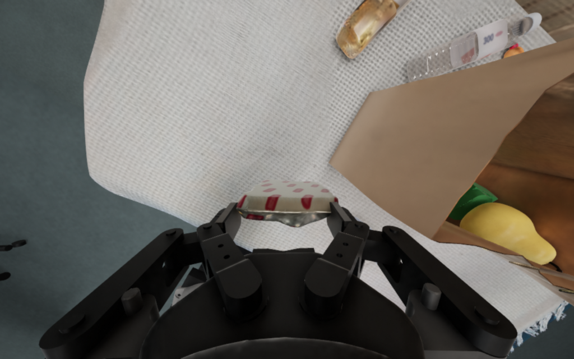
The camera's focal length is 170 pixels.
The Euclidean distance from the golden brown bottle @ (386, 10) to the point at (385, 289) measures 63.0 cm.
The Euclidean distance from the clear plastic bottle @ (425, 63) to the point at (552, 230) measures 30.4 cm.
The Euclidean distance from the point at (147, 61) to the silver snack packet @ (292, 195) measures 40.5 cm.
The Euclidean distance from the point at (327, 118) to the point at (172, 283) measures 36.0 cm.
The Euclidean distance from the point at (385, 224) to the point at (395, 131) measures 30.8 cm.
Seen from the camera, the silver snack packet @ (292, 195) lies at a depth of 14.9 cm.
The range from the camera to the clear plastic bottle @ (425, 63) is 29.4 cm.
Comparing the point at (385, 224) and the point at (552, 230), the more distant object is the point at (385, 224).
